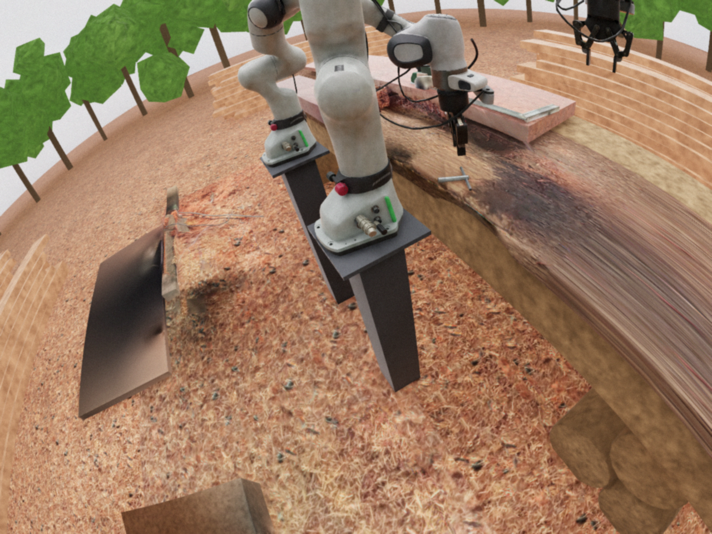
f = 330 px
Can you see whether pixel [355, 162] or pixel [334, 280] is farther from the camera? -> Pixel [334, 280].
Depth of pixel [300, 149] from the viewer, in inches? -> 45.7 in.
Give me the range from the camera to pixel [277, 50]. (in inches) -> 34.1 in.
